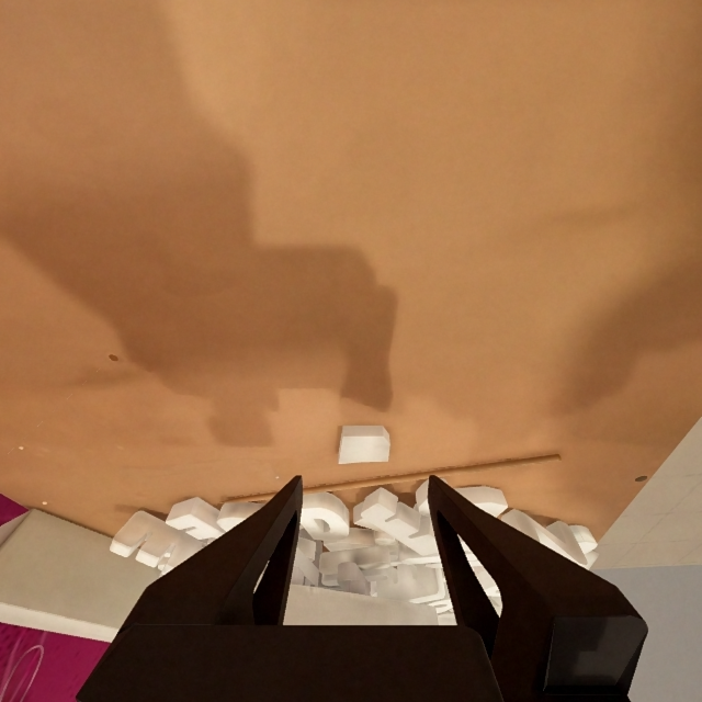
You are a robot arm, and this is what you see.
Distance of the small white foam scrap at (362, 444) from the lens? 175 millimetres
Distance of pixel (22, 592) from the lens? 220 millimetres
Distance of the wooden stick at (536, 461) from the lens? 191 millimetres
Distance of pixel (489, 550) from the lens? 80 millimetres
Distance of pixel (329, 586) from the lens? 283 millimetres
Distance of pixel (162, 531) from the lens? 238 millimetres
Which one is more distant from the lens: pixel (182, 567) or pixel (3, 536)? pixel (3, 536)
